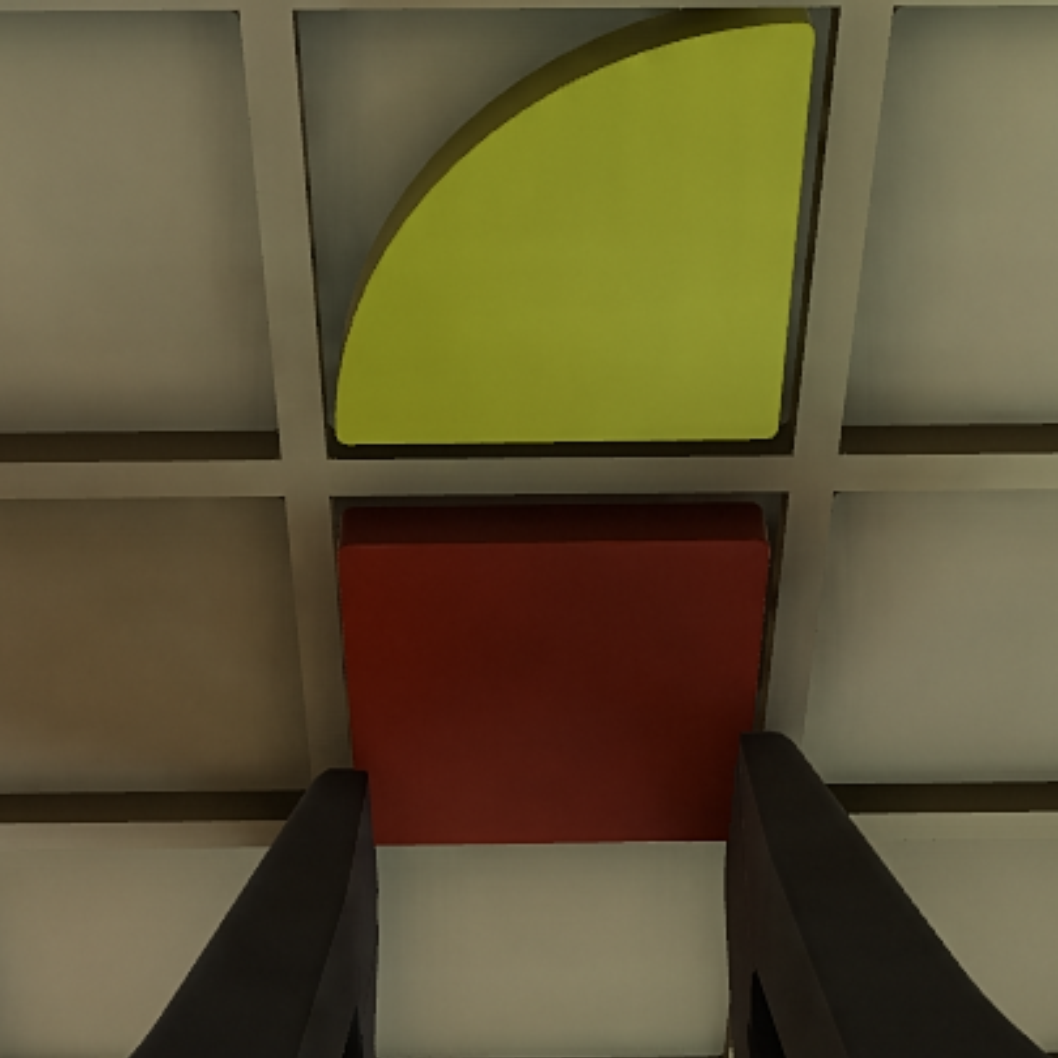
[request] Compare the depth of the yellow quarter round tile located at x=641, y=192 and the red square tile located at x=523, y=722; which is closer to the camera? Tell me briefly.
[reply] The nearer one is the yellow quarter round tile.
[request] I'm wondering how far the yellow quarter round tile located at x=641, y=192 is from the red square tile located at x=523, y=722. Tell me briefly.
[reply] Roughly 0.036 meters in a straight line.
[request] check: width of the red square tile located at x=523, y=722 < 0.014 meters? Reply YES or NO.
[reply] NO
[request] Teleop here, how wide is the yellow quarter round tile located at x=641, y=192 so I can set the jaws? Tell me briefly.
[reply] roughly 0.022 meters
